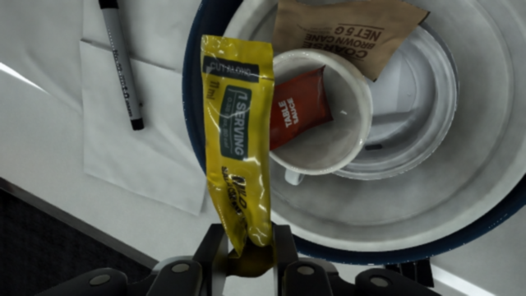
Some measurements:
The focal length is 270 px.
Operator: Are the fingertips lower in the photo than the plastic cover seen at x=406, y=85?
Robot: Yes.
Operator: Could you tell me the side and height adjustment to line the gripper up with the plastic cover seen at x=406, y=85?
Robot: Adjust 83 millimetres right and 76 millimetres up.
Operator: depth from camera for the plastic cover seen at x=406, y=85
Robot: Its depth is about 148 millimetres.
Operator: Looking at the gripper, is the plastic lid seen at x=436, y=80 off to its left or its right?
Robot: Hmm, right.
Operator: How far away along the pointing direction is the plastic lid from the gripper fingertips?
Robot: I'd say 14 millimetres.
